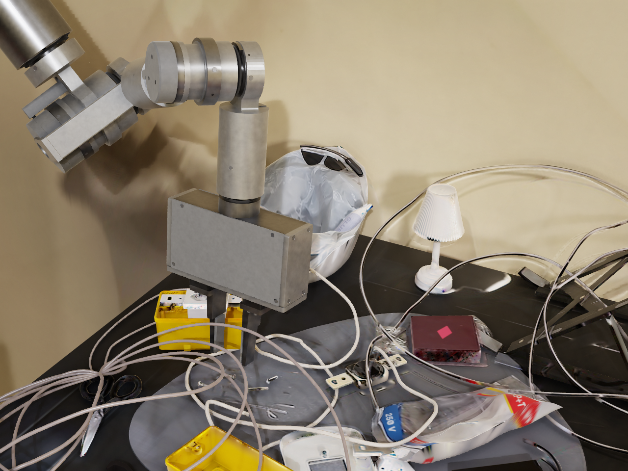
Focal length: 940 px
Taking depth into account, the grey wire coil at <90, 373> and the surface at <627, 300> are 57 centimetres apart.
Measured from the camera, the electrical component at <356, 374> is 101 centimetres away.
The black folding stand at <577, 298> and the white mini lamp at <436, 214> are 19 centimetres apart.
